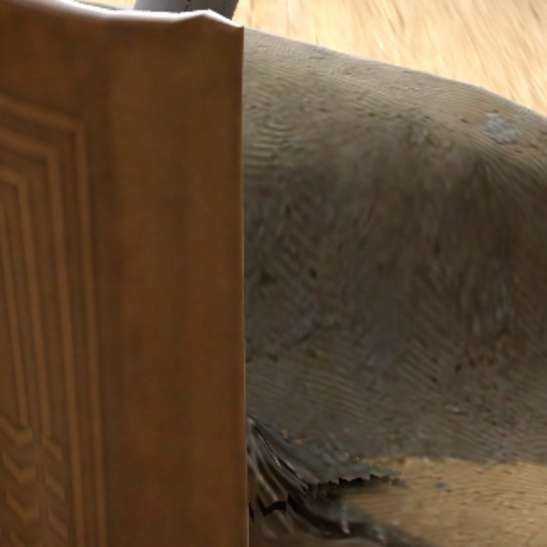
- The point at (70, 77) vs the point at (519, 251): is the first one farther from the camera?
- No.
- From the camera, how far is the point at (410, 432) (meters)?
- 1.88 m.
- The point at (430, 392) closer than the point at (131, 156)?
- No.
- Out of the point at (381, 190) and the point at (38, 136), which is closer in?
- The point at (38, 136).
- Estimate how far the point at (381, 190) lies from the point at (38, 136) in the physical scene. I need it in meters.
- 0.98 m.
